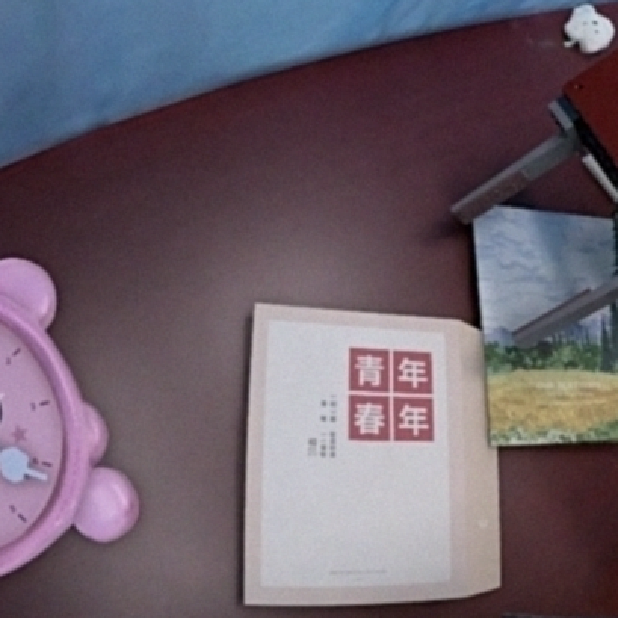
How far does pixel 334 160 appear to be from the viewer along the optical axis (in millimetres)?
423

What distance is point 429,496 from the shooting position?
339 millimetres

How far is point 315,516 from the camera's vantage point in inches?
12.84

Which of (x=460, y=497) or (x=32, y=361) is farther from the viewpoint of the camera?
(x=460, y=497)

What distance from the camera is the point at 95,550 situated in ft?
1.00

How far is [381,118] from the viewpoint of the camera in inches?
17.58

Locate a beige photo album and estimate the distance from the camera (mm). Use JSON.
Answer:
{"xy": [330, 454], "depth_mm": 338}

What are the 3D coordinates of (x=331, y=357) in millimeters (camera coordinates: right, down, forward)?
(14, 29, 357)

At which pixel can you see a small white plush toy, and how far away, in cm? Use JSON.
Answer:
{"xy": [602, 32], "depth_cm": 53.5}

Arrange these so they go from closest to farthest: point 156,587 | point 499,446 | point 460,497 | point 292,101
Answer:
point 156,587
point 460,497
point 499,446
point 292,101

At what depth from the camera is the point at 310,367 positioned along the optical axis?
0.35 metres

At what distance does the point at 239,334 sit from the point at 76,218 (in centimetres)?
13.1

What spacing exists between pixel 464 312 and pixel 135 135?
0.27 meters

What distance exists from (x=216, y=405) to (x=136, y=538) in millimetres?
94

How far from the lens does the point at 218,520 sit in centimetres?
32.9

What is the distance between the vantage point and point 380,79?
0.46 m

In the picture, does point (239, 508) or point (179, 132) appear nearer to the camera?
point (239, 508)

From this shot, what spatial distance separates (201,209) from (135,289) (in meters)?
0.07

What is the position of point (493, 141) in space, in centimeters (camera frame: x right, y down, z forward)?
(15.5, -14.3, 47.0)
